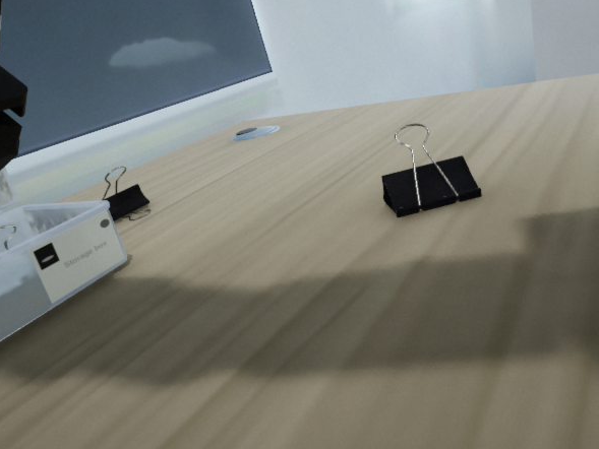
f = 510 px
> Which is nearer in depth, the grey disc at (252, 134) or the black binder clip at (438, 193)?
The black binder clip
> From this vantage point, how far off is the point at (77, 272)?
289 mm
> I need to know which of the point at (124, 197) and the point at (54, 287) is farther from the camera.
The point at (124, 197)
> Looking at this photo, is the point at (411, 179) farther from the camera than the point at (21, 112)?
Yep
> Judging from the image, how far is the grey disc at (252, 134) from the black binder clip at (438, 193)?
398 mm
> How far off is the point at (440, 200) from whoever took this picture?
285 mm
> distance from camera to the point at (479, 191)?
285 mm
